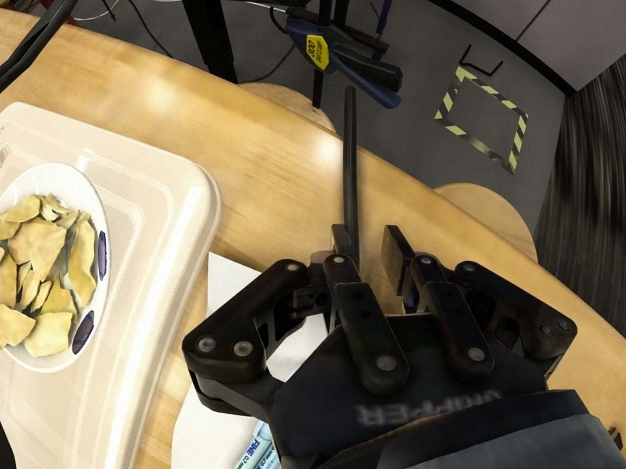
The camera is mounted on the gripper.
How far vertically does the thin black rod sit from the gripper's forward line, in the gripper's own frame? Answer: up by 0.009 m
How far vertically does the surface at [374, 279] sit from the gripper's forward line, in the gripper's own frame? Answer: down by 0.030 m
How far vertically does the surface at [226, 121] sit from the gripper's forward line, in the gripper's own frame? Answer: up by 0.059 m
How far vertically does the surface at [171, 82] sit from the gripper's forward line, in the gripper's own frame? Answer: up by 0.094 m
